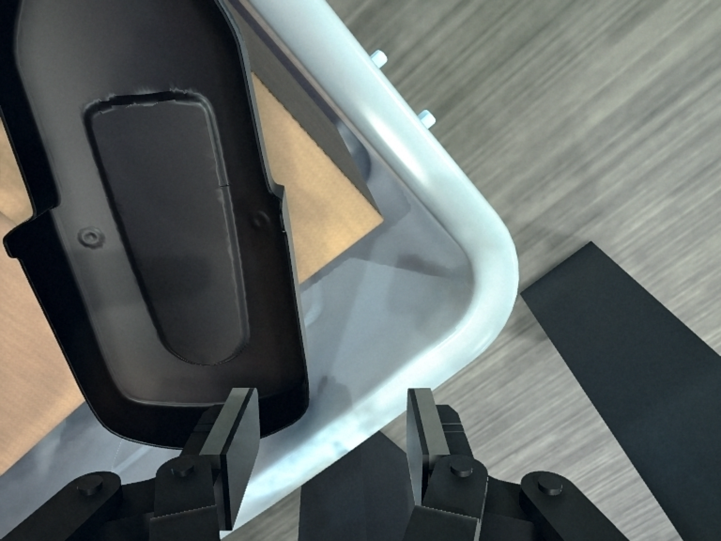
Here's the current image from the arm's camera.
Compared with the jaws, point [44, 307] is off to the left.
Measured left/right from the fingertips, point [258, 179] sits 5.1 cm to the left.
The straight-line distance between the gripper tips and point [323, 140] is 24.2 cm.
Ignoring sideways offset, point [258, 179] is ahead of the fingertips along the gripper's axis by 17.6 cm.
Relative to where the jaws point in the wrist view, point [258, 179] is 5.4 cm up.
Looking down the gripper's axis, the fingertips are behind point [44, 307] by 13.9 cm.
